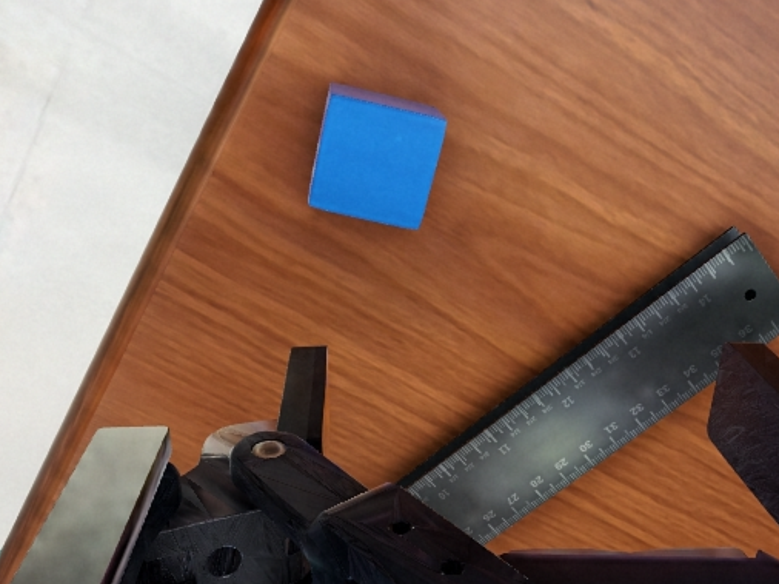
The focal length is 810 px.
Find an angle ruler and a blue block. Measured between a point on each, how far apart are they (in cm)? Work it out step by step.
Angle ruler: at (484, 504), depth ≈ 27.1 cm
Blue block: at (374, 142), depth ≈ 20.1 cm
Gap across the image ≈ 10.9 cm
Depth gap = 27.1 - 20.1 = 7.0 cm
Total distance = sqrt(gap across the image^2 + depth gap^2) = sqrt(10.9^2 + 7.0^2) = 13.0 cm
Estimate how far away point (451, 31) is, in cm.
21.8
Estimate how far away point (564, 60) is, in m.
0.223
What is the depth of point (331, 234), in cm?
24.1
